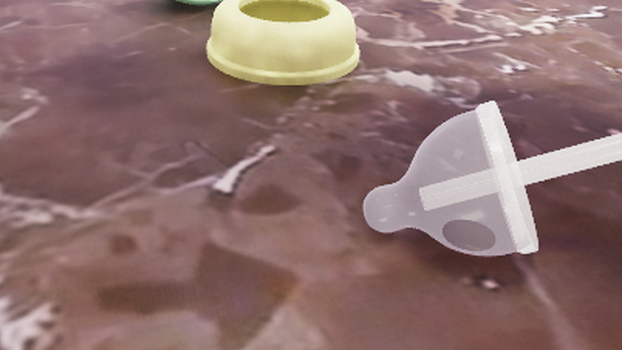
Operator: What's the camera depth reading for the translucent bottle teat at x=449, y=177, in centimetres?
Robot: 12
Operator: How far from the camera would you say point x=273, y=158 is, in centimetres?
Robot: 17
Operator: is the camera less than 30 centimeters away from point x=305, y=285
Answer yes or no.
Robot: Yes
Operator: how far is it the translucent bottle teat at x=449, y=177 to the yellow collar at x=282, y=48
Measure in centimetres.
Robot: 11
Operator: How far off is the yellow collar at x=282, y=48 from whoever took this picture, in centimetres?
Robot: 21
Operator: How far into the scene is point x=17, y=129, counting from the camera, in centimetres?
Robot: 18
